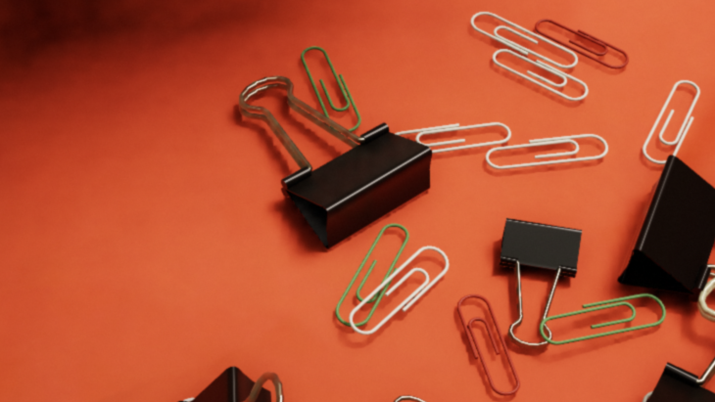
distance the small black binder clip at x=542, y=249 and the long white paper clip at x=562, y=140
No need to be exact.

4 centimetres

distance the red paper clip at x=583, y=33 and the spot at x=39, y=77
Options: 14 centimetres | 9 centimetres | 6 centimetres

14 centimetres

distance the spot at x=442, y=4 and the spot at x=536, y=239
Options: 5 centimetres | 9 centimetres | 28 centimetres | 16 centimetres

9 centimetres

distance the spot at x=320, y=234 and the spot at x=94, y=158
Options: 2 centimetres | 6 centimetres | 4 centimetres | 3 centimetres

6 centimetres

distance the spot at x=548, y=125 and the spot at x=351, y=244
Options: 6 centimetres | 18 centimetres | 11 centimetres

6 centimetres

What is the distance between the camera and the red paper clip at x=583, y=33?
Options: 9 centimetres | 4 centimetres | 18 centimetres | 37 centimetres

37 centimetres

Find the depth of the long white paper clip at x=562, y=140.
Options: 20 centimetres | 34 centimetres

34 centimetres

